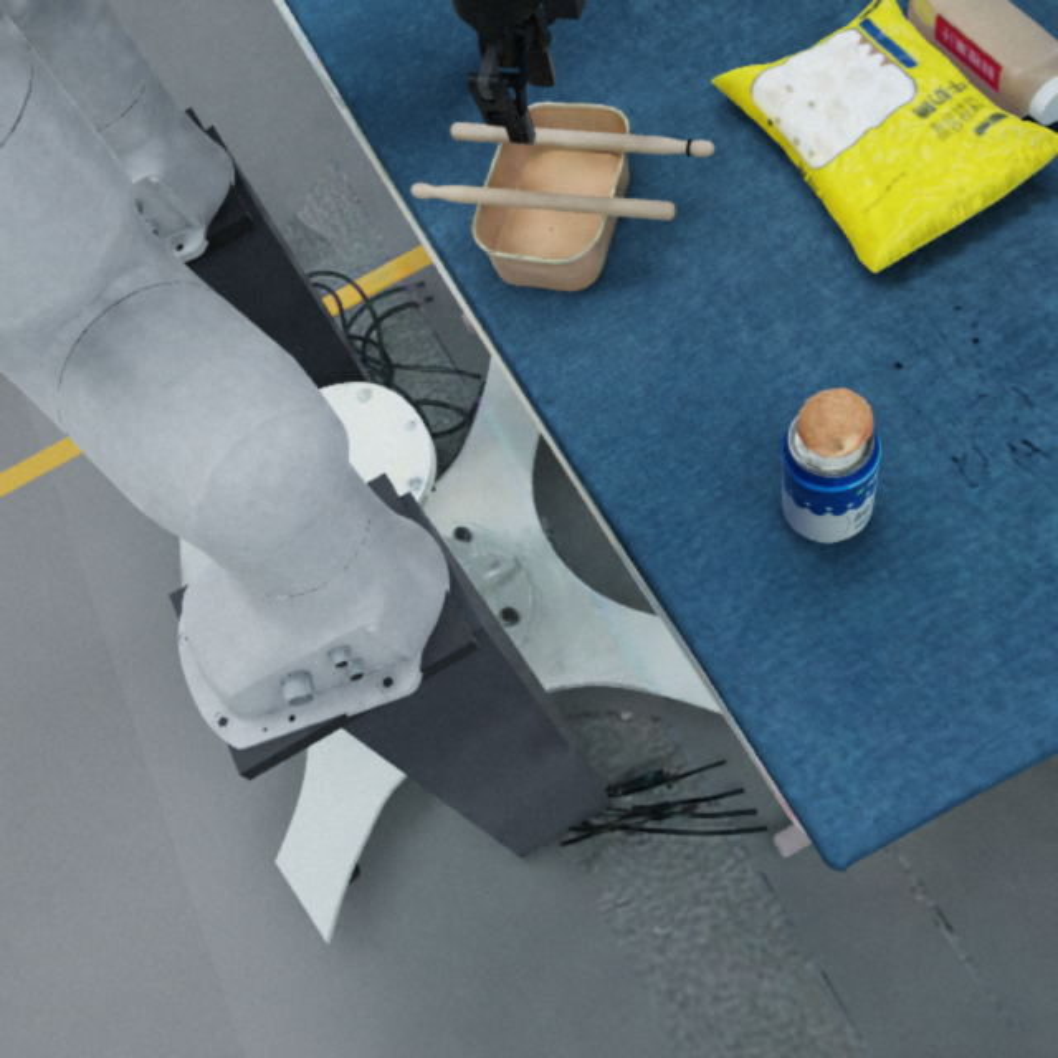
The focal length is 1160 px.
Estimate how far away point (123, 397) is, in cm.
55.2
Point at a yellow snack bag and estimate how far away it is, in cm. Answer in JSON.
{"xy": [919, 139], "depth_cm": 94.2}
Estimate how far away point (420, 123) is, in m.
1.129
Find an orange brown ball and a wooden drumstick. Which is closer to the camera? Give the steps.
Orange brown ball: at (817, 424), depth ~ 74.7 cm
Wooden drumstick: at (516, 199), depth ~ 98.0 cm
Depths: 74.7 < 98.0
Closer to the camera: orange brown ball
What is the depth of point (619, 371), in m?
0.966
